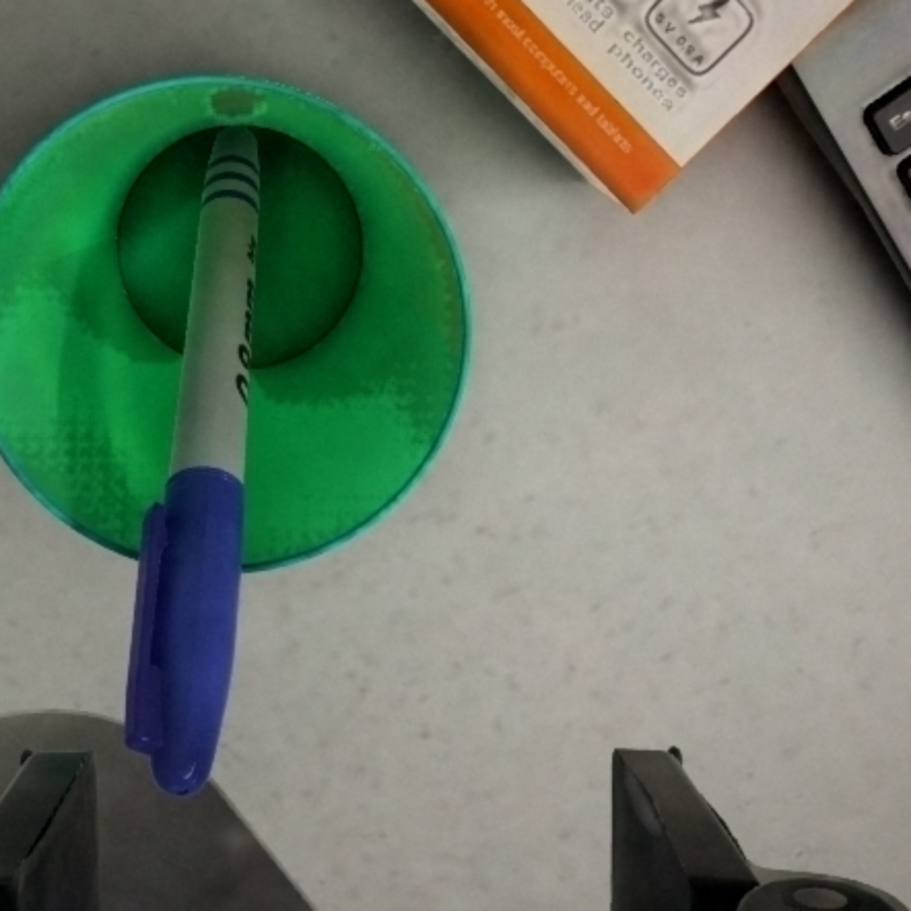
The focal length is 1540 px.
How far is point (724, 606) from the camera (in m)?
0.332
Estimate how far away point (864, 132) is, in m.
0.285
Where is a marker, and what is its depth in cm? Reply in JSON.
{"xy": [221, 240], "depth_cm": 27.2}
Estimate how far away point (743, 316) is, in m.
0.315
